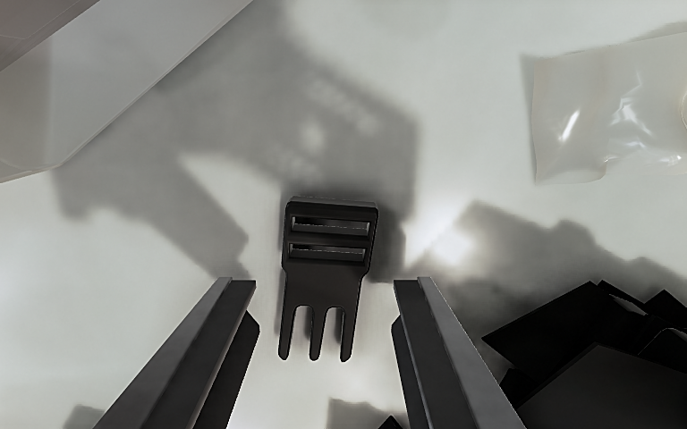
> Tell me which of the spot at (x=51, y=340) and the spot at (x=403, y=291) is more distant from the lens.
I think the spot at (x=51, y=340).
> Tell me which of the spot at (x=579, y=8) and the spot at (x=88, y=225) is more distant from the lens.
I think the spot at (x=88, y=225).
> Along the viewing direction, how far away is the spot at (x=37, y=236)? [meters]
0.130 metres from the camera.
> What's the distance to the black buckle at pixel (x=323, y=283) from the camera position? [meters]
0.125 metres.
> Distance of the spot at (x=349, y=239) from the lens? [meters]
The camera is 0.120 metres from the spot at (x=349, y=239).
